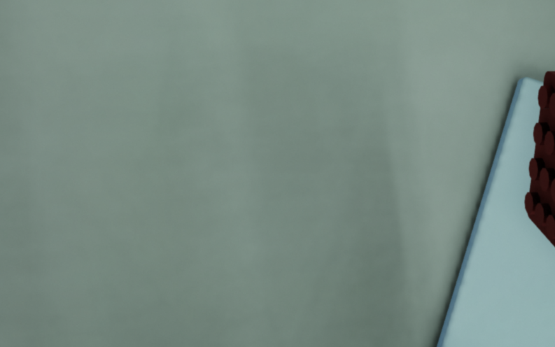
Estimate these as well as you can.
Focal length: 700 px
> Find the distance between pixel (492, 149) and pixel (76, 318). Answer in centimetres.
They're about 9.6 cm apart.
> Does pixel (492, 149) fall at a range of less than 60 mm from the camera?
nope
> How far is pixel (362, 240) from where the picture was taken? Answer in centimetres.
15.0 cm from the camera.
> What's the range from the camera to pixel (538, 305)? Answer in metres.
It's about 0.147 m away.
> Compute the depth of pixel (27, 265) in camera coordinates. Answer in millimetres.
148 mm from the camera.
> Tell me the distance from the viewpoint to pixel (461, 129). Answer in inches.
Approximately 5.9 in.
